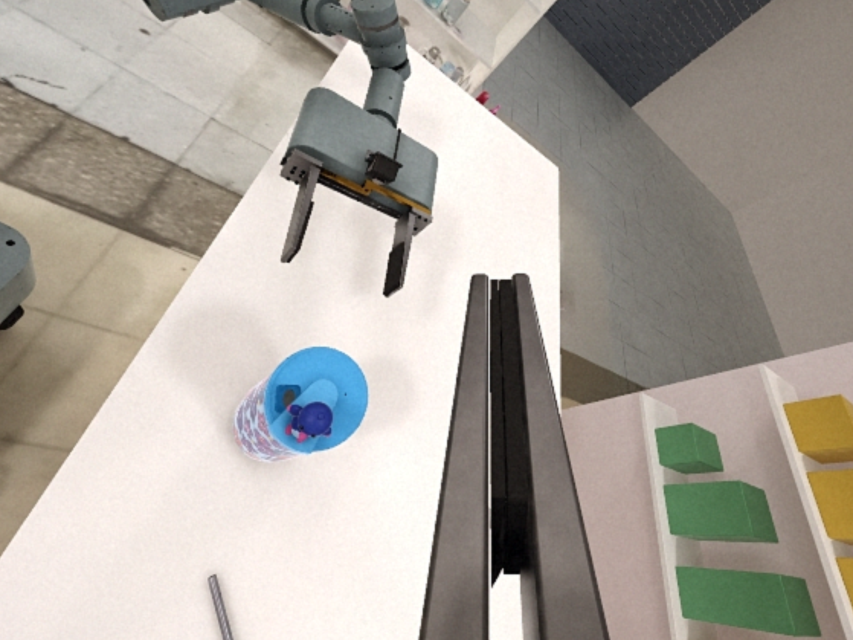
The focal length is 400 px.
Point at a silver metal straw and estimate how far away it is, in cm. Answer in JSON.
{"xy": [220, 607], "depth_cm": 31.7}
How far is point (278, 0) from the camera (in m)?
0.548
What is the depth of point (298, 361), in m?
0.314
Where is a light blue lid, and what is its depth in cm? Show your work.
Pixel: (324, 405)
Opposite edges: (264, 413), (367, 385)
Span in the image = sqrt((367 - 264)^2 + (413 - 385)^2) = 107 px
True span: about 7.9 cm
Distance = focal length * true span / span in the image = 400 * 7.9 / 107 = 29.5 cm
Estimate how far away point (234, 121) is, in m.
1.615
